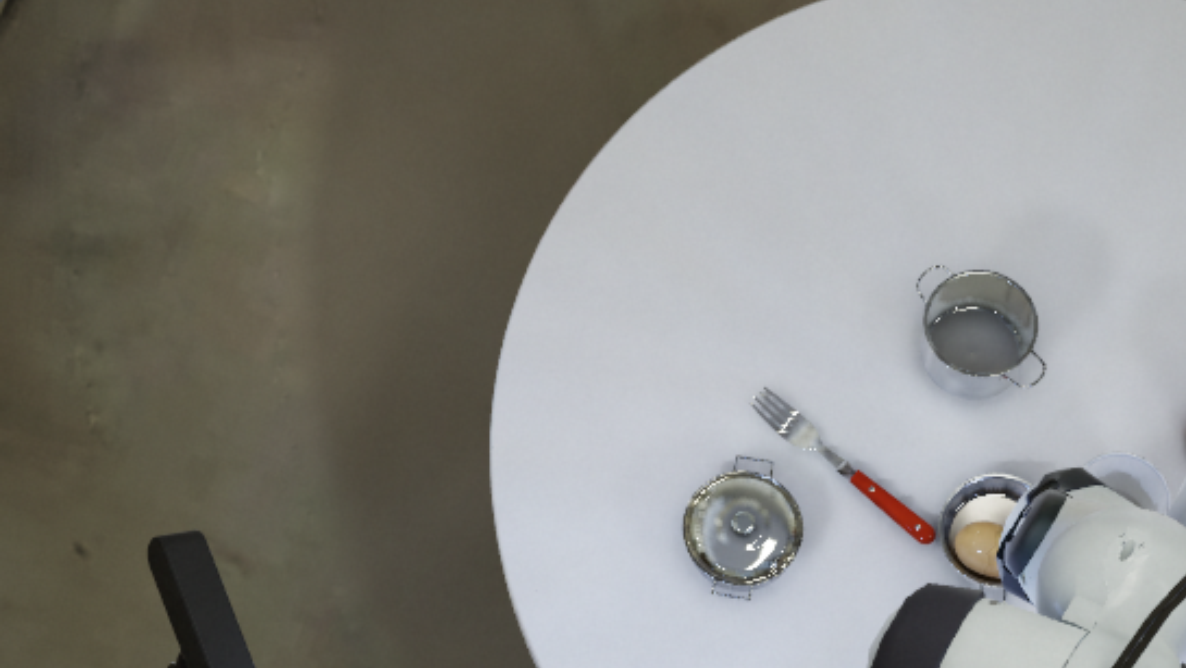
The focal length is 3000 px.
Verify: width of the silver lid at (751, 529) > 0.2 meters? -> No
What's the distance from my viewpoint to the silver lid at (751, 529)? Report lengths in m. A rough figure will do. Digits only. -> 2.5
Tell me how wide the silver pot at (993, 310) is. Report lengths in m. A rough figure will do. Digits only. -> 0.1
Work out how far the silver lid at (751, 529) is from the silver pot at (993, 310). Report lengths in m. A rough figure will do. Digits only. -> 0.3
